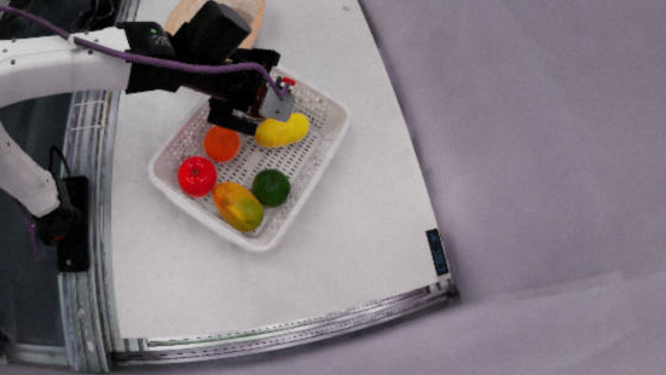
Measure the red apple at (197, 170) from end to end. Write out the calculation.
Physical span ≈ 7.6 cm
Edges: (197, 156), (197, 198)
Apparent span = 198 − 156 = 42 px
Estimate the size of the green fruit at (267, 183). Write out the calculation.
Physical span ≈ 7.3 cm
Edges: (257, 174), (285, 201)
Apparent span = √((285 − 257)² + (201 − 174)²) = 39 px
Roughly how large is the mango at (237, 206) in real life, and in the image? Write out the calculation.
Physical span ≈ 10.9 cm
Edges: (216, 185), (258, 227)
Apparent span = √((258 − 216)² + (227 − 185)²) = 59 px
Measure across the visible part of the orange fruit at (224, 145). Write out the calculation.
Physical span ≈ 7.3 cm
Edges: (203, 139), (239, 150)
Apparent span = √((239 − 203)² + (150 − 139)²) = 38 px
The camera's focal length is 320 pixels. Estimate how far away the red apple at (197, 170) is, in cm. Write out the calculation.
Depth = focal length × physical span ÷ apparent span = 320 × 7.6 ÷ 42 = 57.9 cm
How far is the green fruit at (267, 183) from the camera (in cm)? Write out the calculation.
Depth = focal length × physical span ÷ apparent span = 320 × 7.3 ÷ 39 = 59.9 cm
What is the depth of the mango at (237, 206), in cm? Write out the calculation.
Depth = focal length × physical span ÷ apparent span = 320 × 10.9 ÷ 59 = 59.1 cm
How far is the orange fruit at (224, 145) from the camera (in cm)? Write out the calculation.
Depth = focal length × physical span ÷ apparent span = 320 × 7.3 ÷ 38 = 61.5 cm
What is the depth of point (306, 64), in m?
0.813
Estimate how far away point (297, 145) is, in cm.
69.8
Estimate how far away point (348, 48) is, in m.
0.876
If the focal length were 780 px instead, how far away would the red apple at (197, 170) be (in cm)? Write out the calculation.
Depth = focal length × physical span ÷ apparent span = 780 × 7.6 ÷ 42 = 141.1 cm
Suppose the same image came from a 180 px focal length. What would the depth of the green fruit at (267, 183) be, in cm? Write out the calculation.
Depth = focal length × physical span ÷ apparent span = 180 × 7.3 ÷ 39 = 33.7 cm
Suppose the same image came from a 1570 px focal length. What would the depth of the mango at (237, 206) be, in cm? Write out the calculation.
Depth = focal length × physical span ÷ apparent span = 1570 × 10.9 ÷ 59 = 290.1 cm
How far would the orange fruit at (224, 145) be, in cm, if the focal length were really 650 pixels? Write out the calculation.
Depth = focal length × physical span ÷ apparent span = 650 × 7.3 ÷ 38 = 124.9 cm
